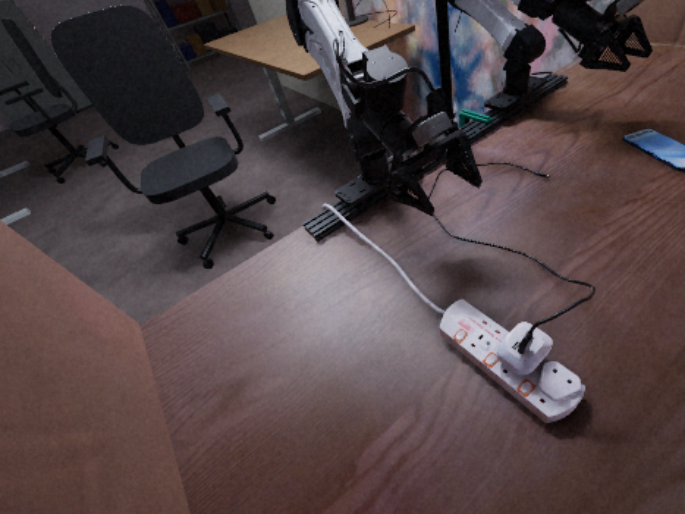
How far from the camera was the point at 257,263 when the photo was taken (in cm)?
74.2

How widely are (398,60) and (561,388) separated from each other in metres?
0.48

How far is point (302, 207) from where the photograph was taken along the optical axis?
2.23m

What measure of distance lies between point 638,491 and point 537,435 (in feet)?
0.34

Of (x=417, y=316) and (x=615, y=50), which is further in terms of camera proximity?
(x=615, y=50)

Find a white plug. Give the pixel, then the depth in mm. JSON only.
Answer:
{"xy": [559, 382], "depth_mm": 367}

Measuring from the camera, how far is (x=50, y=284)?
538 mm

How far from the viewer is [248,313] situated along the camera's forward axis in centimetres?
64.9

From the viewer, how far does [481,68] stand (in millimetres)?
1603

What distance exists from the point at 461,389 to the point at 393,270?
0.814 feet

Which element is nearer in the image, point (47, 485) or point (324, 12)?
point (47, 485)

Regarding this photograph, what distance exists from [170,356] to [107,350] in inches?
4.13

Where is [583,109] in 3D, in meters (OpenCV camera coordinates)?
(0.651, -0.392, 0.804)

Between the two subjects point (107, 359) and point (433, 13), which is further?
point (433, 13)

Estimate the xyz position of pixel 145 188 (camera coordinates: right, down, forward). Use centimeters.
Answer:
(-92.4, -33.0, 184.4)

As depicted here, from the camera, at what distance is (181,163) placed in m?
1.95

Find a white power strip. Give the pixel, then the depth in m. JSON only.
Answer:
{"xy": [486, 337], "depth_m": 0.442}

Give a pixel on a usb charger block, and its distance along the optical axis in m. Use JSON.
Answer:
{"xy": [527, 362], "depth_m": 0.372}

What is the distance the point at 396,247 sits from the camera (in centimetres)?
65.4

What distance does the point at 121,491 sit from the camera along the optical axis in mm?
375
